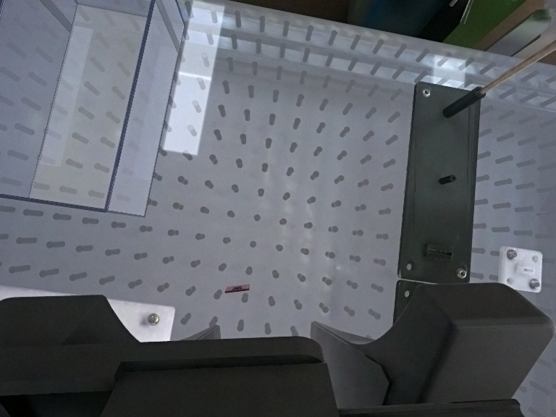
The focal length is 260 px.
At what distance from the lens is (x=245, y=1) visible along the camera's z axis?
1.09 metres

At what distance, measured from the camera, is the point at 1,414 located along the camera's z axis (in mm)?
37

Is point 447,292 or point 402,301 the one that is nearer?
point 447,292

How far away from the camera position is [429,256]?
24.5 centimetres

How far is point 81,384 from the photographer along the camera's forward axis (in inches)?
1.36

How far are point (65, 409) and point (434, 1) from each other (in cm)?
106.3

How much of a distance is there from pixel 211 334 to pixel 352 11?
4.270ft

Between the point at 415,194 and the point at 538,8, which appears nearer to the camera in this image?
the point at 415,194

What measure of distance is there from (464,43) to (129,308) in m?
1.45

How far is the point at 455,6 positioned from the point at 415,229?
0.86m

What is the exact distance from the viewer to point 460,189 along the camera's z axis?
258mm

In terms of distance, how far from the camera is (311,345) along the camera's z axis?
0.04 metres

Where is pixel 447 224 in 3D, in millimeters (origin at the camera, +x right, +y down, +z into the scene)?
(165, 16, 254)

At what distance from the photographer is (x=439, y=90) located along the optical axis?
267 millimetres

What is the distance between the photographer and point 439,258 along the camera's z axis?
246 millimetres

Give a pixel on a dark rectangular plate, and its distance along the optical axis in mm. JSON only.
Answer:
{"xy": [429, 216], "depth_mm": 253}

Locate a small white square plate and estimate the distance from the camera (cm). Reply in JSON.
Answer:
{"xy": [523, 274], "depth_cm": 25.3}

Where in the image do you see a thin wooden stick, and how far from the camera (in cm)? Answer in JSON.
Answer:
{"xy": [529, 61], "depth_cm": 18.1}

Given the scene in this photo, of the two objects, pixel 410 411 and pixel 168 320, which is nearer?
pixel 410 411

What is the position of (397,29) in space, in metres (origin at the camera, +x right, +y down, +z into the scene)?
(0.392, -0.590, 0.859)
